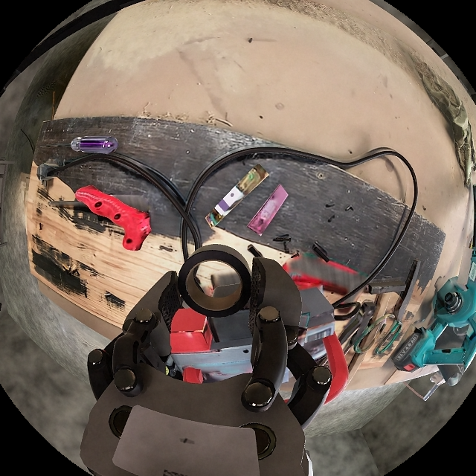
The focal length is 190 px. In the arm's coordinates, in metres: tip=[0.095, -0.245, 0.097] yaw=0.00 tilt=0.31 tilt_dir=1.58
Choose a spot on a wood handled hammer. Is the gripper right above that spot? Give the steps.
Wood handled hammer: pixel (382, 300)
Spot straight below the gripper: (226, 238)
Gap right in the picture ≈ 0.262 m
Gap up in the picture ≈ -0.106 m
Picture right, in the arm's axes = (cos(yaw), sin(yaw)) = (cos(0.00), sin(0.00)) = (1.000, 0.000)
Picture up, in the arm's axes = (-sin(yaw), cos(yaw)) = (0.000, 1.000)
Move = gap right × picture right + gap up × picture up = 0.262 × (1.000, 0.000) + (-0.106) × (0.000, 1.000) = (0.262, -0.106) m
Target = tip + move = (0.095, -0.245) + (0.262, -0.106) = (0.357, -0.351) m
Length of the move = √(0.262² + (-0.106)²) = 0.283 m
Lined up (within 0.02 m)? 0.283 ≥ 0.02, so no
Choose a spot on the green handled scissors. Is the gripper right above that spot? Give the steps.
Green handled scissors: pixel (399, 309)
Spot straight below the gripper: (226, 238)
Gap right in the picture ≈ 0.321 m
Gap up in the picture ≈ -0.136 m
Picture right, in the arm's axes = (cos(yaw), sin(yaw)) = (cos(0.00), sin(0.00)) = (1.000, 0.000)
Picture up, in the arm's axes = (-sin(yaw), cos(yaw)) = (0.000, 1.000)
Move = gap right × picture right + gap up × picture up = 0.321 × (1.000, 0.000) + (-0.136) × (0.000, 1.000) = (0.321, -0.136) m
Target = tip + move = (0.095, -0.245) + (0.321, -0.136) = (0.416, -0.381) m
Length of the move = √(0.321² + (-0.136)²) = 0.349 m
Lined up (within 0.02 m)? 0.349 ≥ 0.02, so no
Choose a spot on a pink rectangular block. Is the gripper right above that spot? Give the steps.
Pink rectangular block: pixel (268, 205)
Spot straight below the gripper: (226, 238)
Gap right in the picture ≈ 0.051 m
Gap up in the picture ≈ 0.043 m
Picture right, in the arm's axes = (cos(yaw), sin(yaw)) = (cos(0.00), sin(0.00)) = (1.000, 0.000)
Picture up, in the arm's axes = (-sin(yaw), cos(yaw)) = (0.000, 1.000)
Move = gap right × picture right + gap up × picture up = 0.051 × (1.000, 0.000) + 0.043 × (0.000, 1.000) = (0.051, 0.043) m
Target = tip + move = (0.095, -0.245) + (0.051, 0.043) = (0.146, -0.202) m
Length of the move = √(0.051² + 0.043²) = 0.067 m
Lined up (within 0.02 m)? 0.067 ≥ 0.02, so no
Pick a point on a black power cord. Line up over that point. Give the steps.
Black power cord: pixel (45, 172)
Spot straight below the gripper: (226, 238)
Gap right in the picture ≈ -0.317 m
Gap up in the picture ≈ 0.123 m
Picture right, in the arm's axes = (cos(yaw), sin(yaw)) = (cos(0.00), sin(0.00)) = (1.000, 0.000)
Picture up, in the arm's axes = (-sin(yaw), cos(yaw)) = (0.000, 1.000)
Move = gap right × picture right + gap up × picture up = -0.317 × (1.000, 0.000) + 0.123 × (0.000, 1.000) = (-0.317, 0.123) m
Target = tip + move = (0.095, -0.245) + (-0.317, 0.123) = (-0.222, -0.122) m
Length of the move = √((-0.317)² + 0.123²) = 0.340 m
Lined up before the move (within 0.02 m)? 0.340 ≥ 0.02, so no
